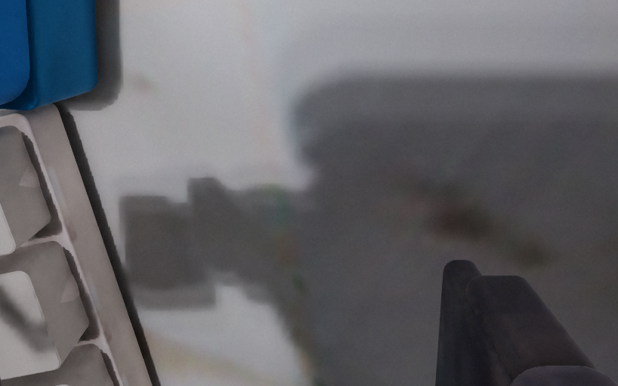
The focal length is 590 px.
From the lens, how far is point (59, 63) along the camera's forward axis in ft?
0.460

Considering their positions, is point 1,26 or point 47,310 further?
point 47,310

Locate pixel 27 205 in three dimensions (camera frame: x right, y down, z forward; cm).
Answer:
(-6.9, 0.3, 14.5)

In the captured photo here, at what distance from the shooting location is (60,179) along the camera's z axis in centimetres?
15.9

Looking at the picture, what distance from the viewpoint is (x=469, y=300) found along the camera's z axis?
67mm

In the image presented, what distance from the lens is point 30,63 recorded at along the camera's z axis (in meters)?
0.128

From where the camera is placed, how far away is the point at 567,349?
0.054 m

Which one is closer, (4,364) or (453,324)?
(453,324)

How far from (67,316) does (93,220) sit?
3.1 centimetres

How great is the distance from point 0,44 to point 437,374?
100 millimetres

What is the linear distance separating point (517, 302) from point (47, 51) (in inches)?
4.59

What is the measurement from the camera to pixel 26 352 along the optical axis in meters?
0.146

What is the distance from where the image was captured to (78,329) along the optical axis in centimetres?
15.8

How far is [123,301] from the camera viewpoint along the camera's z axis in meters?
0.184

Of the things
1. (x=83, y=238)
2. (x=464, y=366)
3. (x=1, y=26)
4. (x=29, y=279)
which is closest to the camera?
(x=464, y=366)

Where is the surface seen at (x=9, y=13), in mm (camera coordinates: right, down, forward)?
(-60, -36, 118)

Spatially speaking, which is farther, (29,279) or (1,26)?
(29,279)

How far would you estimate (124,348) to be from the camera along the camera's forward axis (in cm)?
17.8

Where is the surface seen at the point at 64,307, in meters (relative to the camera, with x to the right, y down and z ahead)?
(-0.063, 0.030, 0.154)

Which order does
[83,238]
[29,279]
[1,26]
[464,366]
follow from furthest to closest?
[83,238] > [29,279] > [1,26] > [464,366]

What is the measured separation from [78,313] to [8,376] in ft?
0.072

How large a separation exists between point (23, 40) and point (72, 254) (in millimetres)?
60
